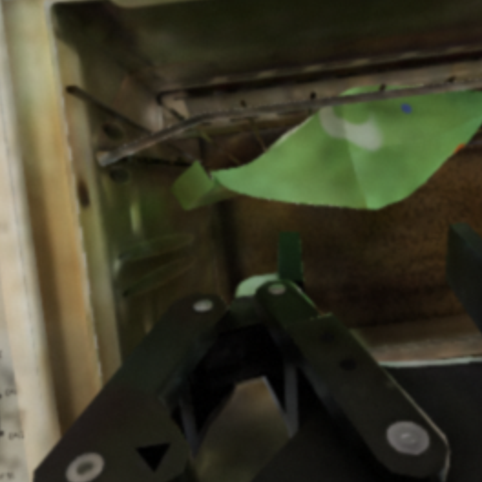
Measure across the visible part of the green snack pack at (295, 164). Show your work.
Actual size ≈ 9.6 cm
Opposite edges: (177, 179), (467, 143)
Size in pixels = √((467 - 177)² + (179 - 143)²) = 292 px
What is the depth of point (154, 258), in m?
0.19
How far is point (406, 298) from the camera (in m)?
0.34
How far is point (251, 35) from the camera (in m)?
0.17
